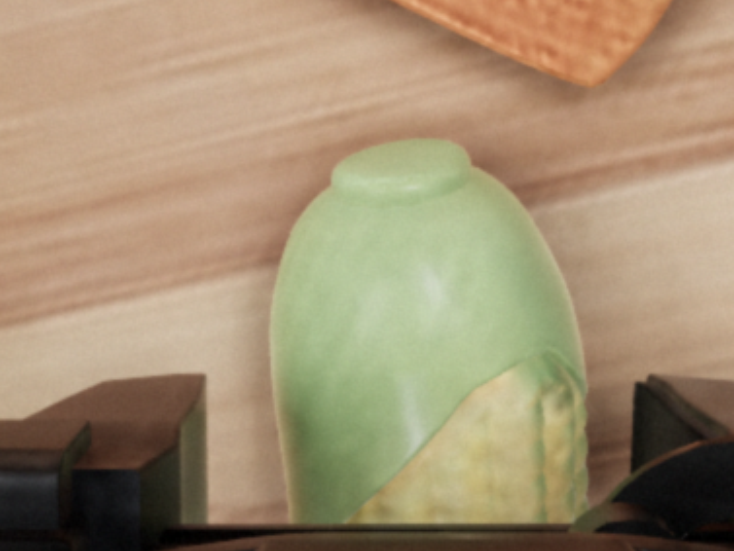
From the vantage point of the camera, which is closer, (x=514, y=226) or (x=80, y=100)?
(x=514, y=226)

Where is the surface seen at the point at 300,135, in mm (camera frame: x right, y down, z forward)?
(-8, -17, 175)

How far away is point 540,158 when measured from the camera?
0.576ft

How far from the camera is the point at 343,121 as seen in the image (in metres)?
0.174

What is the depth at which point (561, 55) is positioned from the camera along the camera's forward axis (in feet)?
0.535

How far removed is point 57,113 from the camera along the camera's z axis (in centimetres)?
17.4

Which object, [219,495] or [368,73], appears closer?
[368,73]

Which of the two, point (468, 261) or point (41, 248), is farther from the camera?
point (41, 248)

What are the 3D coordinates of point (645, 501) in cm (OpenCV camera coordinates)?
(2.1, 1.7, 10.8)

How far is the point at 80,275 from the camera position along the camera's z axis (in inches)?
7.13

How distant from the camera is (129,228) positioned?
179 mm

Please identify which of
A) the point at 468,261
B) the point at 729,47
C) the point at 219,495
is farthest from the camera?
the point at 219,495

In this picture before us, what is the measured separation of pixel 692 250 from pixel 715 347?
0.014m

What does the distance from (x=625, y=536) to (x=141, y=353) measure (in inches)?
3.82

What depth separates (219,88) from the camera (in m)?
0.173

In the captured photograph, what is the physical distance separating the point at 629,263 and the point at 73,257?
0.071 m

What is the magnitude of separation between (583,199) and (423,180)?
0.113 ft

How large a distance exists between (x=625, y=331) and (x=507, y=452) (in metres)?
0.038

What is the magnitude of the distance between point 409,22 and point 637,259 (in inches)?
1.65

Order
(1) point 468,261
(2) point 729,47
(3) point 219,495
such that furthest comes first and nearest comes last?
(3) point 219,495 → (2) point 729,47 → (1) point 468,261

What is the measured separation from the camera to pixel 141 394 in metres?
0.149

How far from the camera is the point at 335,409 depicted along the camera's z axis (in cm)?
15.2

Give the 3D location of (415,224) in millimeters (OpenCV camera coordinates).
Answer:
(5, -5, 148)
